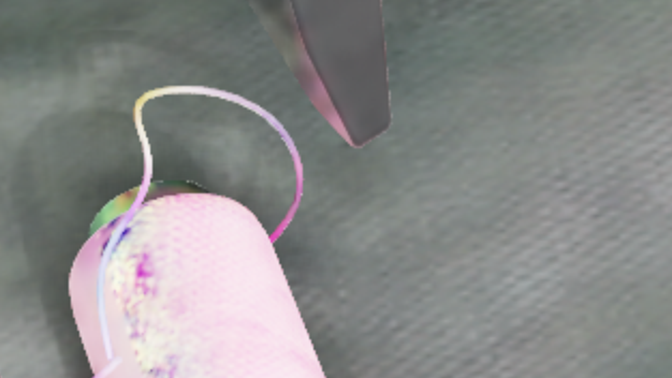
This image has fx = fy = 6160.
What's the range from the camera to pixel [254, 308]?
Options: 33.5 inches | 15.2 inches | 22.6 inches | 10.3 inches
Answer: 22.6 inches
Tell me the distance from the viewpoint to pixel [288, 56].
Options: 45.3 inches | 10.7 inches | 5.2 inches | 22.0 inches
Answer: 22.0 inches
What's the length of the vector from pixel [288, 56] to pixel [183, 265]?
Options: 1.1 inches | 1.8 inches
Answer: 1.1 inches
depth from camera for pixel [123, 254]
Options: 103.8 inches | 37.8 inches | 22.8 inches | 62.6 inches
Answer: 22.8 inches
